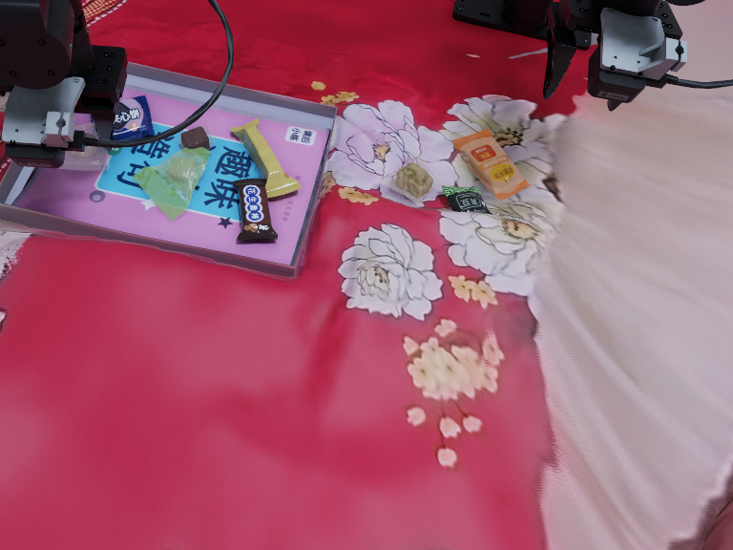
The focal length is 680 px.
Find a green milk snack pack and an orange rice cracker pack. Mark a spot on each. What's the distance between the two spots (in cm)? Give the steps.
Green milk snack pack: pixel (170, 175), depth: about 73.6 cm
Orange rice cracker pack: pixel (491, 174), depth: about 78.6 cm
Gap across the image: about 35.7 cm
Depth gap = 78.6 - 73.6 = 5.0 cm
Straight-line distance = sqrt(gap across the image^2 + depth gap^2) = sqrt(35.7^2 + 5.0^2) = 36.0 cm
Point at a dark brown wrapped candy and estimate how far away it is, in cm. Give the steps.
Pixel: (185, 139)
Opposite edges: (178, 137), (214, 137)
Span in the image = 214 - 178 = 36 px
True span: about 4.0 cm
Distance = focal length * true span / span in the image = 680 * 4.0 / 36 = 75.6 cm
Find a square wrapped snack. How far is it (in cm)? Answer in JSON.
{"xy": [415, 177], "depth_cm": 76.3}
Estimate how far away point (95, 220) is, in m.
0.708
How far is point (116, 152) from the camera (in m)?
0.759
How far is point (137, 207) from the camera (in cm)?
72.4
